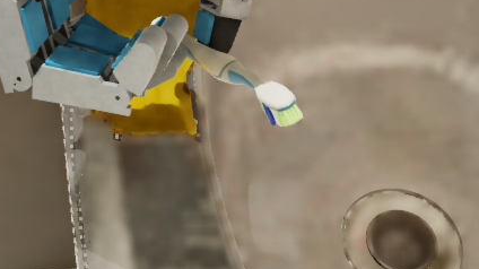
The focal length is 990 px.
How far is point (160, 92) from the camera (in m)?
0.701
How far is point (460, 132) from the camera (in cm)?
86.6
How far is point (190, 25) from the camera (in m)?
0.741
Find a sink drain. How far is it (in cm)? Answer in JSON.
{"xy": [389, 243], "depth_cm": 81.8}
